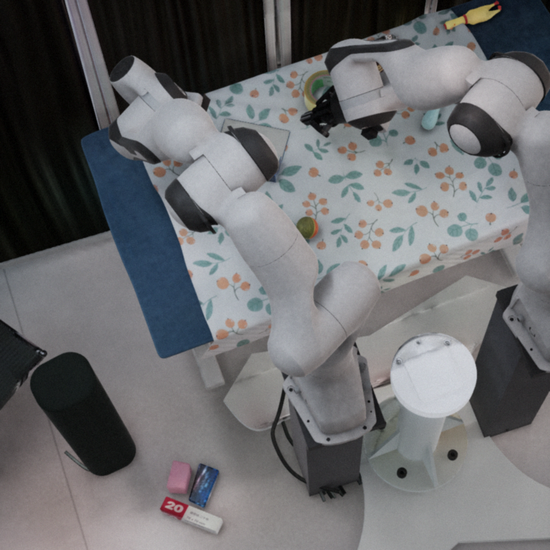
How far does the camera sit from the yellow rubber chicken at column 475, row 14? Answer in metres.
2.83 metres
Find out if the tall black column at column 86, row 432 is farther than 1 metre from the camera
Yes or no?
yes
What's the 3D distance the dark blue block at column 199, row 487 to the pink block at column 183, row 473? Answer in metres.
0.06 metres
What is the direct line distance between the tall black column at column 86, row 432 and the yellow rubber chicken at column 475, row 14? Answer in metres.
1.38 metres
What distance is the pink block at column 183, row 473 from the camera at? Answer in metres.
3.14 metres
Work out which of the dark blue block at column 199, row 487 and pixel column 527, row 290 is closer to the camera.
pixel column 527, row 290
